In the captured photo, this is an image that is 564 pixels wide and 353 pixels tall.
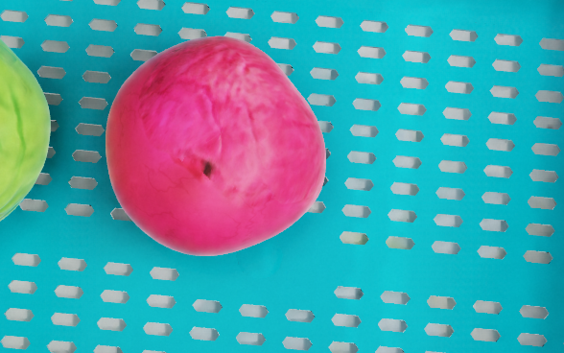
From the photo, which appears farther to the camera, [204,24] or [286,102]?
[204,24]

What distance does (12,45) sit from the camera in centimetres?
45.6

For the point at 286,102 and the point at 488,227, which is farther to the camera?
the point at 488,227

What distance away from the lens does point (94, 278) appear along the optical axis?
440mm

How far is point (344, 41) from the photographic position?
45.3 cm

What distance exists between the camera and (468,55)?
45.2 centimetres

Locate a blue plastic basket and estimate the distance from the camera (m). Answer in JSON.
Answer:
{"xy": [533, 15], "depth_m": 0.454}

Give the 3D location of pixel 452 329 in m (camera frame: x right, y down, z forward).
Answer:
(0.055, 0.050, 0.439)

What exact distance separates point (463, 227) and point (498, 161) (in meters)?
0.025

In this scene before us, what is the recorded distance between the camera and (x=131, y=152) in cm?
39.3

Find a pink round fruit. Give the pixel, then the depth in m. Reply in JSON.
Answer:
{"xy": [205, 127], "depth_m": 0.383}

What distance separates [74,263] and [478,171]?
0.447 feet

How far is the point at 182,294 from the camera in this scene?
43.9 centimetres

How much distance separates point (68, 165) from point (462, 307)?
137 millimetres

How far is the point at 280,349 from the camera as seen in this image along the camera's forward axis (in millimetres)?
436

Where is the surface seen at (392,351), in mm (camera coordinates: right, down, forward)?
(36, 57, 440)

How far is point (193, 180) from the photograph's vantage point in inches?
15.12

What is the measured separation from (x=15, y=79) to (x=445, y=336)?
160 millimetres
